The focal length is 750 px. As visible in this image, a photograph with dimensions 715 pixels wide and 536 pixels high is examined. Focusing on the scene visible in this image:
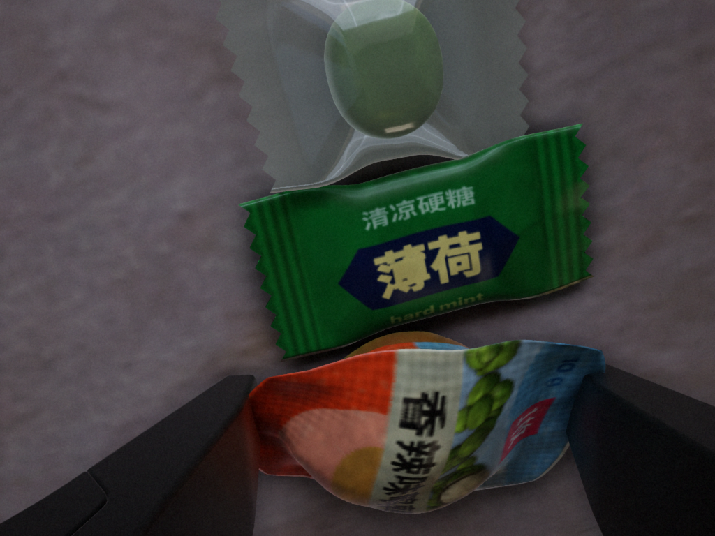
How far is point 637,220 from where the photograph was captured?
11.0 centimetres

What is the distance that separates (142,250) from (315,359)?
31 millimetres

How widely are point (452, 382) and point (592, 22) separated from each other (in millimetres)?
52

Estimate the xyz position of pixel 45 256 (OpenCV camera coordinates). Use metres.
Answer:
(-0.045, -0.002, 0.107)

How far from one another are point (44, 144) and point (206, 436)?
49 millimetres

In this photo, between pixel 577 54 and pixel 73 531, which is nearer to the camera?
pixel 73 531

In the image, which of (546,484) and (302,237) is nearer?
(302,237)

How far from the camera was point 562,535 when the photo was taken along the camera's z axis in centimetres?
12.7

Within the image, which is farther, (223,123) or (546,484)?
(546,484)

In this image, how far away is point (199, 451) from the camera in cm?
7.6

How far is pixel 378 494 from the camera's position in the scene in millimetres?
99

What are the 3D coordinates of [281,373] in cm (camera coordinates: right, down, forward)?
(-1.2, 1.6, 11.5)

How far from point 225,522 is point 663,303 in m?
0.07

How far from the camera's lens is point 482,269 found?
0.341ft

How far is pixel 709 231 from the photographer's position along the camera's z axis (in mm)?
111

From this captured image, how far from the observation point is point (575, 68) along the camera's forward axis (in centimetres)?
10.2

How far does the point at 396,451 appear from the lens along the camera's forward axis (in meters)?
0.09
